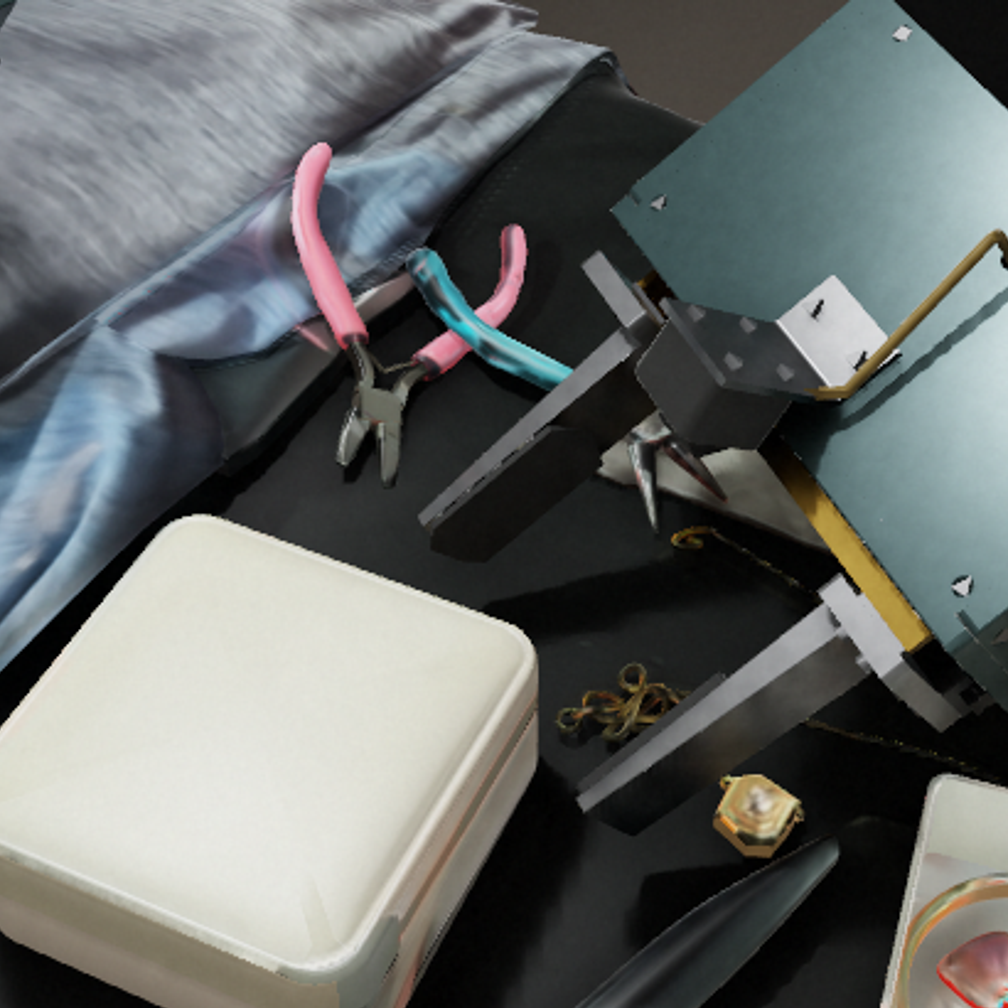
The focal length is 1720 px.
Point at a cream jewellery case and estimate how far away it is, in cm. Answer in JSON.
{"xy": [237, 751], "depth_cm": 36.6}
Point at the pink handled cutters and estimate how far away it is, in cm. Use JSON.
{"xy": [382, 406], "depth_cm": 48.4}
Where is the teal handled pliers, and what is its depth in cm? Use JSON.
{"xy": [431, 288], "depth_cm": 50.5}
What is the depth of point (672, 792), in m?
0.384
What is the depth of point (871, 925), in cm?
40.0
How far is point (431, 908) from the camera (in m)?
0.373
